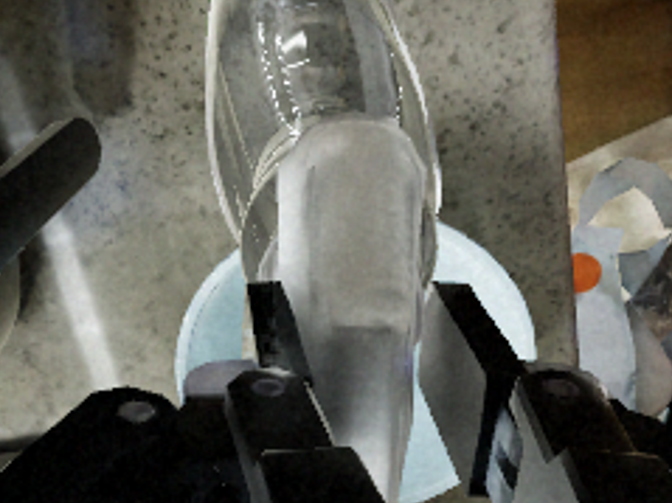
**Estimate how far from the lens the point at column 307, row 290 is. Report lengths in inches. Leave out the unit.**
5.6

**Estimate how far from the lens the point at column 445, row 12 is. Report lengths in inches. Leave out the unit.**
19.9

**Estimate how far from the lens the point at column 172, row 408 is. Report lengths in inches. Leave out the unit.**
4.7

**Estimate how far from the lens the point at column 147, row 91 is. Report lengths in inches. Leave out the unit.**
19.9

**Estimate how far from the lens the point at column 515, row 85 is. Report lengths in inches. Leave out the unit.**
20.6

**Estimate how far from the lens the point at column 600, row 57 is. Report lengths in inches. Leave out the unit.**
55.5

